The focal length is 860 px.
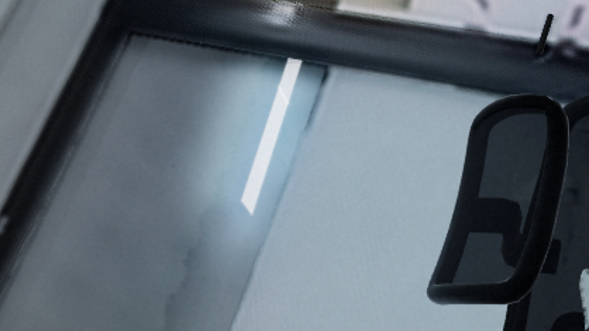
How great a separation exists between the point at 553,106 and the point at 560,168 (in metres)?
0.091

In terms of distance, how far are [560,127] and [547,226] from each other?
0.145 metres

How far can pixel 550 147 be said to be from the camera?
1.154 m

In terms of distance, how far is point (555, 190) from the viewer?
1129 millimetres

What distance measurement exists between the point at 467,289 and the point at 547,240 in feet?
0.402

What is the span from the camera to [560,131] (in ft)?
3.795

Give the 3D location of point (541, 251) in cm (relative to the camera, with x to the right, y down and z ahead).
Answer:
(31.8, 11.1, 109.5)

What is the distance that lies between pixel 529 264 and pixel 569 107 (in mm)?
341

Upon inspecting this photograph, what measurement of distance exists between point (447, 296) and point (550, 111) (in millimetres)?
293

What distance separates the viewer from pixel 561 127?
1.159 meters

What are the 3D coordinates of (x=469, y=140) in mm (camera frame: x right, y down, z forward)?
(267, -38, 1295)

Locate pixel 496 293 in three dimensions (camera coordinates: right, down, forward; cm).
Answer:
(25.5, 16.2, 107.8)

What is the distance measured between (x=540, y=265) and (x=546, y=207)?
0.078m

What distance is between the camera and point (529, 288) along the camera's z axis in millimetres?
1079

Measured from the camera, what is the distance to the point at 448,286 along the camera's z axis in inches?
44.72

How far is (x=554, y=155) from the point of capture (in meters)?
1.145

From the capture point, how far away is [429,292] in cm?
118.2

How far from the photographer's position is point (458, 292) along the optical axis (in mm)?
1114
